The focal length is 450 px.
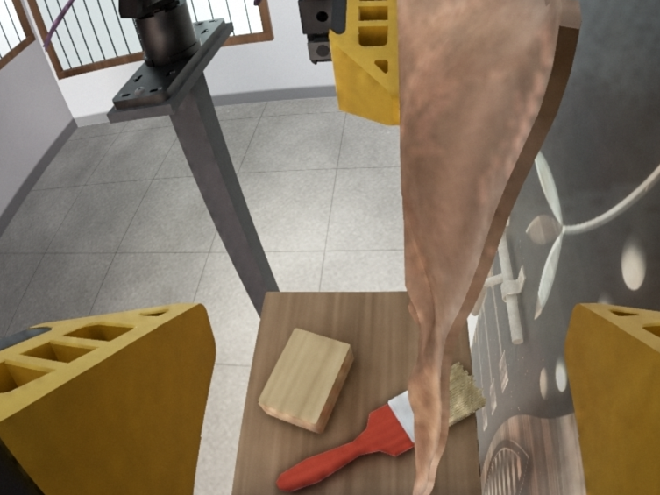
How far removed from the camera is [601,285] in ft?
1.052

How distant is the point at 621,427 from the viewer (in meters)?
0.058

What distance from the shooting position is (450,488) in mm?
346

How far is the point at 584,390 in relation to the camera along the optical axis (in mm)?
76

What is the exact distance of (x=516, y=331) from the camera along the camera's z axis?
1.875ft

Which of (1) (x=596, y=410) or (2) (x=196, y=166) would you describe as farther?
(2) (x=196, y=166)

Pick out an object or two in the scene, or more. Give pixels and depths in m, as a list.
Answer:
- wooden sanding block (305, 403): 0.391 m
- brush (386, 436): 0.375 m
- cloth (464, 158): 0.038 m

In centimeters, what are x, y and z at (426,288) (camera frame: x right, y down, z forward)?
(1.5, 0.7, 6.9)

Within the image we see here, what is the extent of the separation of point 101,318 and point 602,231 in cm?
35.9

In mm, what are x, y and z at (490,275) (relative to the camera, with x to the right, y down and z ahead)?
(323, 58, 864)

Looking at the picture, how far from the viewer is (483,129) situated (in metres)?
0.035

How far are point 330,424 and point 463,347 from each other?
0.507 ft

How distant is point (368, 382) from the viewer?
42.8cm

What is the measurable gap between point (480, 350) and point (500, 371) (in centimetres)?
24.5

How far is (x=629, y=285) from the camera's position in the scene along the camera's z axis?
26.9 centimetres

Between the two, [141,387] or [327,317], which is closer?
[141,387]

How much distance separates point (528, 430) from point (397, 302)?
10.77 inches

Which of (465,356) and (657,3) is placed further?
(465,356)
